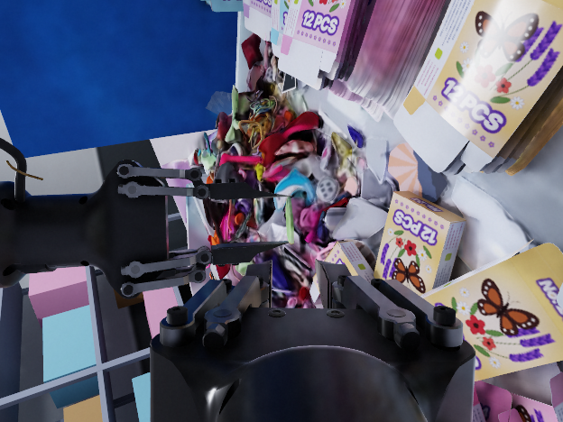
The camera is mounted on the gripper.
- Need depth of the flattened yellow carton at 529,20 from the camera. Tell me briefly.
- The depth is 213 millimeters.
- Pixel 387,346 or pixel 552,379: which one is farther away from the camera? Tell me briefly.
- Pixel 552,379, it's more distant.
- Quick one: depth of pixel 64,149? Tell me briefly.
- 684 millimeters from the camera.
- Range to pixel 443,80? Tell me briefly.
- I'd say 273 millimeters.
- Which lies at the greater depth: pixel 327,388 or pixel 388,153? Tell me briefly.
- Pixel 388,153 is further away.
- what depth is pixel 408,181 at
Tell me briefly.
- Depth: 379 millimeters.
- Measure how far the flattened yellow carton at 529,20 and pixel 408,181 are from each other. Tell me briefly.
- Approximately 183 millimeters.
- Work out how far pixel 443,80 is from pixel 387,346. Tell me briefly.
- Best guess: 215 millimeters.
